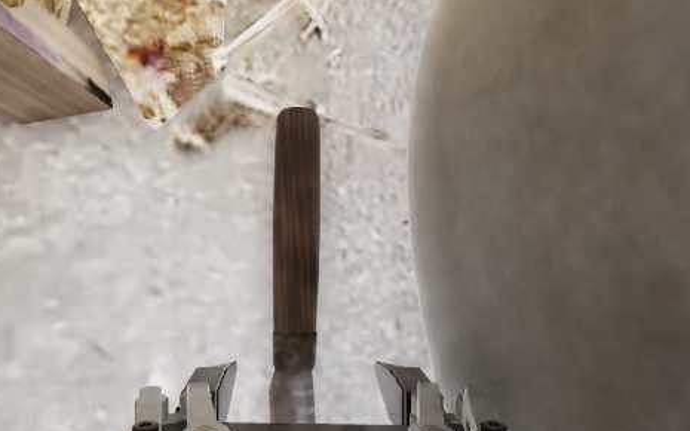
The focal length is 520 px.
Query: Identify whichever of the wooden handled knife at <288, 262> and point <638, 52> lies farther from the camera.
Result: wooden handled knife at <288, 262>
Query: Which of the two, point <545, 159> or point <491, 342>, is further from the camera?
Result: point <491, 342>
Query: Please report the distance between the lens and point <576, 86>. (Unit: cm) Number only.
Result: 13.4
